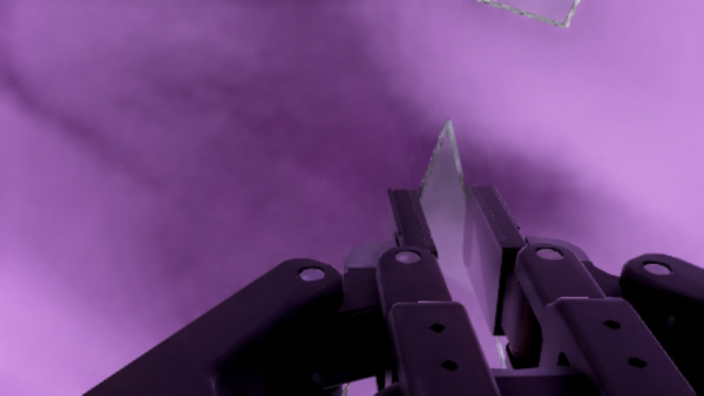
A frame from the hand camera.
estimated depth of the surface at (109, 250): 20.2cm
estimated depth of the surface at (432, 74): 19.0cm
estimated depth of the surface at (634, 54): 19.1cm
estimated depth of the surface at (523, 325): 13.1cm
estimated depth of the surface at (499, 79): 19.1cm
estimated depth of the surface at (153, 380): 9.3cm
